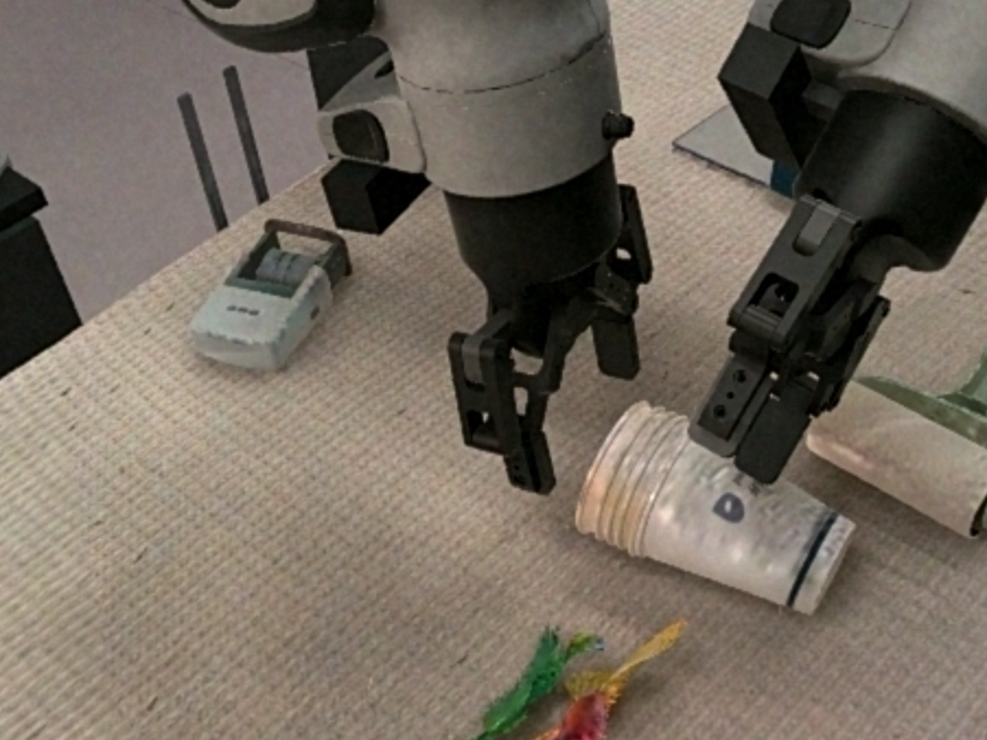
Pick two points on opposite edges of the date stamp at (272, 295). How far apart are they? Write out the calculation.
Physical span ≈ 6.7 cm
Opposite edges: (229, 265), (315, 324)
Span in the image = √((315 - 229)² + (324 - 265)²) = 104 px
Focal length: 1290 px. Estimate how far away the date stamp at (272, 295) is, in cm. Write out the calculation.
Distance from the camera = focal length × physical span / span in the image = 1290 × 6.7 / 104 = 83.1 cm
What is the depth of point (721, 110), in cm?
93.5
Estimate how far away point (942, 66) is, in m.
0.506
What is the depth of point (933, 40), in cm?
50.7
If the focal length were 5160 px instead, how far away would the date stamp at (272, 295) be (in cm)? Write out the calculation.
Distance from the camera = focal length × physical span / span in the image = 5160 × 6.7 / 104 = 332.4 cm
